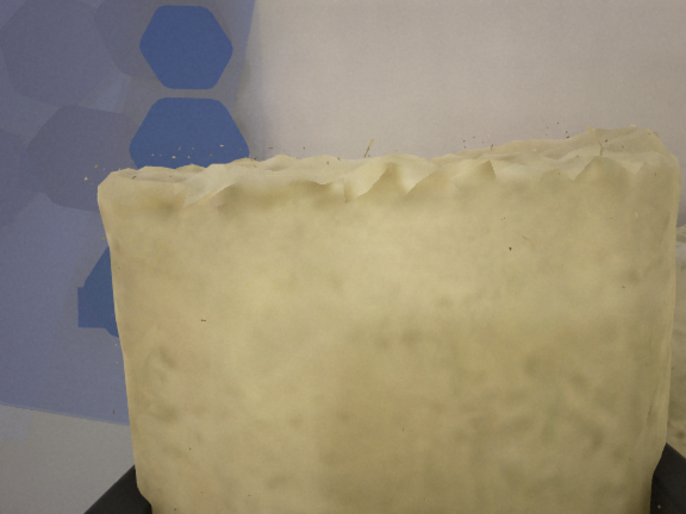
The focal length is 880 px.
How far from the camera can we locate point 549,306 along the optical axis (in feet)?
0.256

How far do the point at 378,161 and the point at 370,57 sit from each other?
0.435 feet

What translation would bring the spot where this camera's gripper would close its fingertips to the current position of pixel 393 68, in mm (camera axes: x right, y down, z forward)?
(5, -70, 91)

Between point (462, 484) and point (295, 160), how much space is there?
3.5 cm

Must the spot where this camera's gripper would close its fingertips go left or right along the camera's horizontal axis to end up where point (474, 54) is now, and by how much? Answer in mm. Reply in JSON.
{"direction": "right", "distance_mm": 23}

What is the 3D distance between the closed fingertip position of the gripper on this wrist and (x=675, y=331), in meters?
0.081

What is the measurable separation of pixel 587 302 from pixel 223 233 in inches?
1.31

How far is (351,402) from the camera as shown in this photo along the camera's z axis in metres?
0.078

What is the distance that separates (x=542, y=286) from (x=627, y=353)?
12 mm

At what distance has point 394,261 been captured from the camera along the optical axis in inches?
3.00

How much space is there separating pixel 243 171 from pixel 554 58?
5.55 inches

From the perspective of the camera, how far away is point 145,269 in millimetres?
84

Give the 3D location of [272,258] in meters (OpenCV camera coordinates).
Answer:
(-0.006, 0.000, 0.077)

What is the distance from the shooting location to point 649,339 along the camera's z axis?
8.3 cm

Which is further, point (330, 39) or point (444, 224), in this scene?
point (330, 39)

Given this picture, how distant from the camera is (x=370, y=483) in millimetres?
79

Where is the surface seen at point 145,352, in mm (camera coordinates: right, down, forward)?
(-19, 9, 87)

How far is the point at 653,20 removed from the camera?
199 mm

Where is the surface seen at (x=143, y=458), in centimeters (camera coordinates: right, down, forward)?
(-2.0, 2.1, 9.1)

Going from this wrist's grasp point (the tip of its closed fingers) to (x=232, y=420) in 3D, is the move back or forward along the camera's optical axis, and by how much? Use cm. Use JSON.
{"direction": "back", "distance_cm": 3.3}

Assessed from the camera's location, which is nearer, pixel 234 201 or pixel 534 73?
pixel 234 201

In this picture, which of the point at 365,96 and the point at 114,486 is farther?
the point at 365,96

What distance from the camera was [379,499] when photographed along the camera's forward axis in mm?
80

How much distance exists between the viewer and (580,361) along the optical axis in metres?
0.080
